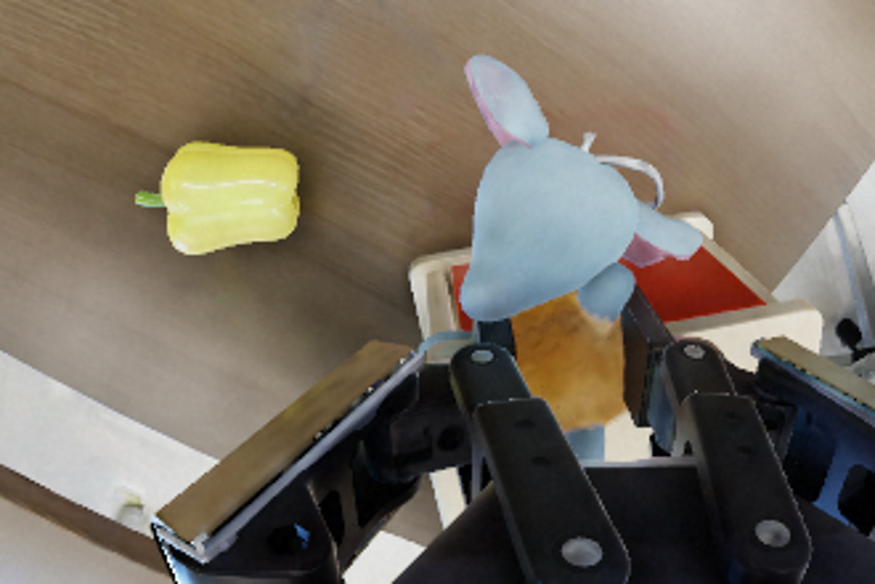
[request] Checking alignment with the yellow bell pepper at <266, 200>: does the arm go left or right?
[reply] Left
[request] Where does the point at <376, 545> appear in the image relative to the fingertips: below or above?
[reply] Below
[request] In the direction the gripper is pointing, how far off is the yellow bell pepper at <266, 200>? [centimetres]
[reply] ~10 centimetres
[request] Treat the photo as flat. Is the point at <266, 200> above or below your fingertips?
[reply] Above
